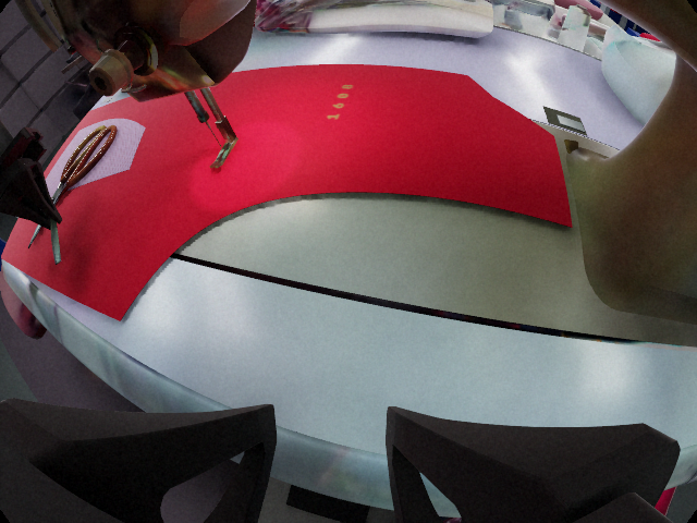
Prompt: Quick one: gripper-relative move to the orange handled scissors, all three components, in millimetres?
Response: left by 366 mm / up by 183 mm / forward by 185 mm

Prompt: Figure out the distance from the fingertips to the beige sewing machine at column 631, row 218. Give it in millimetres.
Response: 218 mm

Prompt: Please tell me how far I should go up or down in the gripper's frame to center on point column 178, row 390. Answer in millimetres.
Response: down by 29 mm

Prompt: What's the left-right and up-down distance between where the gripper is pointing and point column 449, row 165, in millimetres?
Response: right by 77 mm / up by 122 mm

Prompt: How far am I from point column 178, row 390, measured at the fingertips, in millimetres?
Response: 127 mm

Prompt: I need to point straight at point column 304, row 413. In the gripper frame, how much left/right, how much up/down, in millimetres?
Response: left by 18 mm / down by 28 mm

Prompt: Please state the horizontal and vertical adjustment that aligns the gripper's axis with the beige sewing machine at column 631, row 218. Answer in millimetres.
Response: right by 197 mm / up by 82 mm

